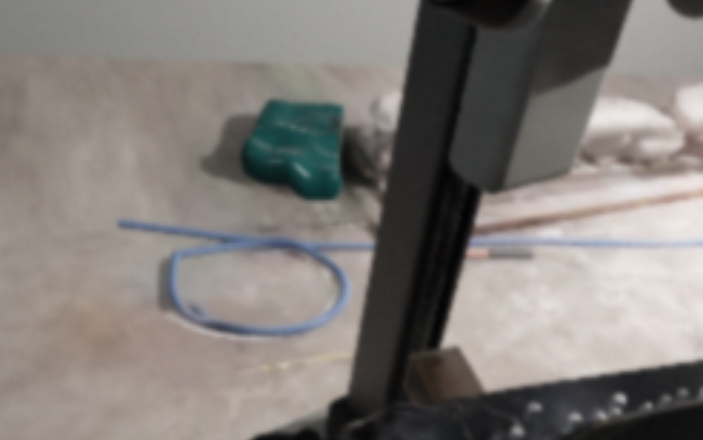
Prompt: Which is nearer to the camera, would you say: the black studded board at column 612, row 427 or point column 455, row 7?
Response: The black studded board at column 612, row 427

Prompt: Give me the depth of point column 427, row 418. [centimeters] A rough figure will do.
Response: Around 35 cm

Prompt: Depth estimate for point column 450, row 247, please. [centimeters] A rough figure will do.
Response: Around 107 cm

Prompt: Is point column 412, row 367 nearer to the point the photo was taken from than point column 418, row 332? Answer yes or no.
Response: Yes

